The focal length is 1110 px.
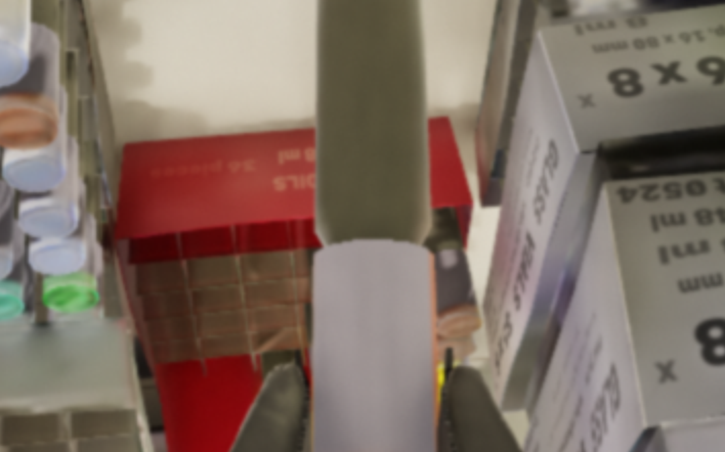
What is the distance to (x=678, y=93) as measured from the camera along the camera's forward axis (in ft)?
0.780

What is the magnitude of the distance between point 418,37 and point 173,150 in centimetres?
25.6

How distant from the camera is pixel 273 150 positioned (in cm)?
38.9

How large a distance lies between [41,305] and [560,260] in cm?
24.3

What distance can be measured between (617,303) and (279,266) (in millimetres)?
224

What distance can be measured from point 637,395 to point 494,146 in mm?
188

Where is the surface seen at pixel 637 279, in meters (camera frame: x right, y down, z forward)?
(0.050, 0.010, 0.203)

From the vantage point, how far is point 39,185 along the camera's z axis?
0.269m

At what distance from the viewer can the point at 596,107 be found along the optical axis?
23.7 centimetres

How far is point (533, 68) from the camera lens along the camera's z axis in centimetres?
26.0

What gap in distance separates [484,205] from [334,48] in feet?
0.866

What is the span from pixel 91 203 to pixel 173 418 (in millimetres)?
168

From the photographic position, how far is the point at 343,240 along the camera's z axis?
133 millimetres

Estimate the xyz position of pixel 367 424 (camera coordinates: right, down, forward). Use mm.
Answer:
(1, 22, 123)

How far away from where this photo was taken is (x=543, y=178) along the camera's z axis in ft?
0.845

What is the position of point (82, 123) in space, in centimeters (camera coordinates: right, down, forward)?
(-8.3, -3.0, 32.4)

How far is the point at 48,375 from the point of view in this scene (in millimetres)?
322

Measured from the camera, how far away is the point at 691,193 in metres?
0.214
